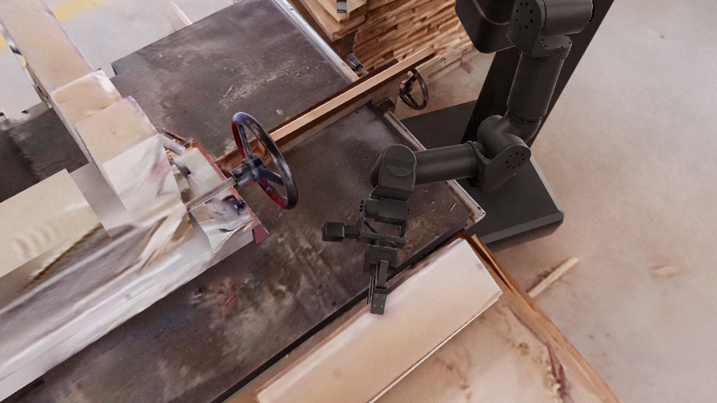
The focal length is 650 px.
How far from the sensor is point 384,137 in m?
1.613

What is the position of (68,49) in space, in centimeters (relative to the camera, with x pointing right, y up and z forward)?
(-58.8, 30.9, 129.7)

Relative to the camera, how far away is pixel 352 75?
69.04 inches

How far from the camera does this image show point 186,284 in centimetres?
139.5

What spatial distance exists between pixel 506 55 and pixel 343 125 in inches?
20.43

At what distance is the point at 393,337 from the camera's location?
1273mm

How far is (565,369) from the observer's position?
1.367m

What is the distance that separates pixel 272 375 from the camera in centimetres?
132.5

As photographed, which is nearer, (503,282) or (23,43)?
(23,43)

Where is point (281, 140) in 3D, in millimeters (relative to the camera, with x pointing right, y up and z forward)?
(-182, 144, 1524)

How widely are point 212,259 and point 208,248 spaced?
51 mm

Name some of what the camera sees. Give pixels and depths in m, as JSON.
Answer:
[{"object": "long wooden strip", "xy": [371, 86], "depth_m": 1.612}, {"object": "black handwheel", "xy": [238, 177], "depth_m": 1.293}, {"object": "small handwheel", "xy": [407, 90], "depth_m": 1.789}]

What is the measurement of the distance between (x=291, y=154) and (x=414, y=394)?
631 mm

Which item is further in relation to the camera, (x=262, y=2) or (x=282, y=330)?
(x=262, y=2)

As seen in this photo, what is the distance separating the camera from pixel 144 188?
3.844ft

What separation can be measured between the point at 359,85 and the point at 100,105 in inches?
25.89

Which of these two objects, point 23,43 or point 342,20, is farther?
point 342,20

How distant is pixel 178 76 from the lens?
5.433 ft
